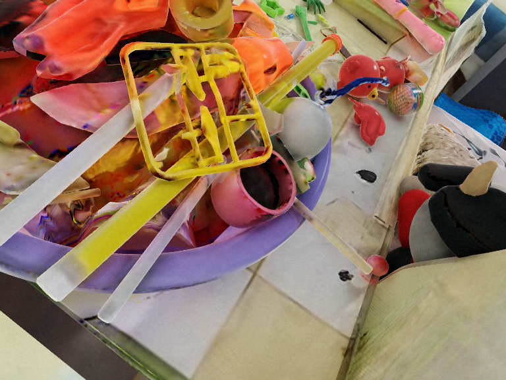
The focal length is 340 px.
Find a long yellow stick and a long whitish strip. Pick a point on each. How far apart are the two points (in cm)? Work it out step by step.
Long yellow stick: at (82, 266), depth ~ 16.8 cm
Long whitish strip: at (22, 213), depth ~ 17.3 cm
Offset in the image plane ~ 4.1 cm
Depth offset = 17.3 - 16.8 = 0.5 cm
Straight-line distance = sqrt(offset in the image plane**2 + depth offset**2) = sqrt(4.1**2 + 0.5**2) = 4.1 cm
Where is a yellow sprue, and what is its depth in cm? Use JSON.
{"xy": [192, 78], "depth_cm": 22.8}
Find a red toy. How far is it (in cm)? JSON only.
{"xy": [376, 123], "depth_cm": 49.4}
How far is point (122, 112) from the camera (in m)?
0.210
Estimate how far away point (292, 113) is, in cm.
27.6
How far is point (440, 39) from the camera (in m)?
0.625
